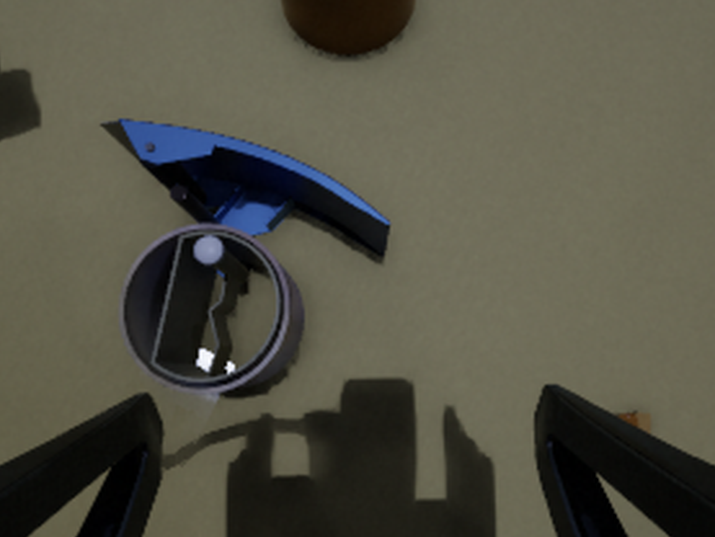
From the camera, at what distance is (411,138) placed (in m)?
0.265

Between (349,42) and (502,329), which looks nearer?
(502,329)

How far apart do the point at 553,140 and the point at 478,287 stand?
0.351 ft

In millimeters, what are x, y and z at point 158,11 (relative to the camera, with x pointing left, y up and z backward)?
(132, 164, -293)

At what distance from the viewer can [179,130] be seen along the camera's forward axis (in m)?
0.206

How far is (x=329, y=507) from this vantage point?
203mm

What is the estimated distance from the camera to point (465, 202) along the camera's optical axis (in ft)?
0.826

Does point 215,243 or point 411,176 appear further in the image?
point 411,176

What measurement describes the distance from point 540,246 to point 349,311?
123mm

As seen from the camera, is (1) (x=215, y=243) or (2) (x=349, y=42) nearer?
(1) (x=215, y=243)

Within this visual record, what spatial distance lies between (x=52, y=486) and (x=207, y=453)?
0.563 ft

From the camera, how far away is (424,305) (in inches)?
9.22

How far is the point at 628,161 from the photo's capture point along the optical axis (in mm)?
257

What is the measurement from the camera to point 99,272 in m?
0.244

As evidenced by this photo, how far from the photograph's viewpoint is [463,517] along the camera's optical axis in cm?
20.0

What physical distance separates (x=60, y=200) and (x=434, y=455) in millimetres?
278

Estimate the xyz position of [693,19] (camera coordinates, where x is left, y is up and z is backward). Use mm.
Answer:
(-220, 155, -284)

